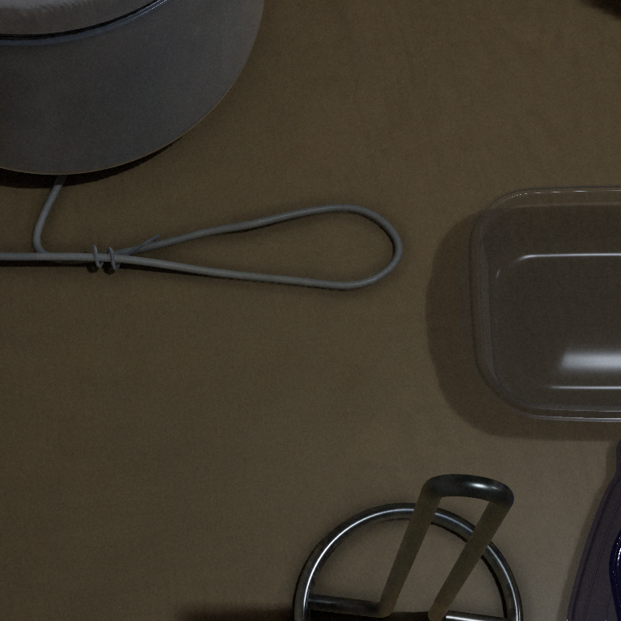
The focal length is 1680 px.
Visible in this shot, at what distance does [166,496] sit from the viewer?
3.324 feet

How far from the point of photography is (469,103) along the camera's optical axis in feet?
3.635

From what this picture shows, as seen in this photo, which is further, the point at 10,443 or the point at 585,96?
the point at 585,96

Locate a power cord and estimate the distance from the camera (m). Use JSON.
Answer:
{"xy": [88, 258], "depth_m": 1.046}

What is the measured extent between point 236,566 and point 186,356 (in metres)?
0.136

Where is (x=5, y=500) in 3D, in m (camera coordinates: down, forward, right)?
(0.115, 1.009, -0.184)

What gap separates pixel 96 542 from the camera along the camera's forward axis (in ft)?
3.288

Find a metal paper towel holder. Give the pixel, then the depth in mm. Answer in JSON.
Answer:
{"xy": [456, 523], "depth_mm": 1004}

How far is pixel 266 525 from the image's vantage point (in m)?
1.009

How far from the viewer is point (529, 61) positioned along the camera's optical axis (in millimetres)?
1120

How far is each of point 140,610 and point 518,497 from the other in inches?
9.36

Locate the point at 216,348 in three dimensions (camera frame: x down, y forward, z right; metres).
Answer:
(0.023, 1.046, -0.059)

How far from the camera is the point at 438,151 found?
109.5cm

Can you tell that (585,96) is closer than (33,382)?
No

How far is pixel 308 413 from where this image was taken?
1033 millimetres

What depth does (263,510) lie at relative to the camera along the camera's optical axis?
1.012 m

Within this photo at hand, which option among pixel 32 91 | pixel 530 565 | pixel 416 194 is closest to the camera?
pixel 32 91

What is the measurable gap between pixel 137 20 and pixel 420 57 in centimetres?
27.8

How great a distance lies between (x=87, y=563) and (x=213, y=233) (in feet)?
0.730
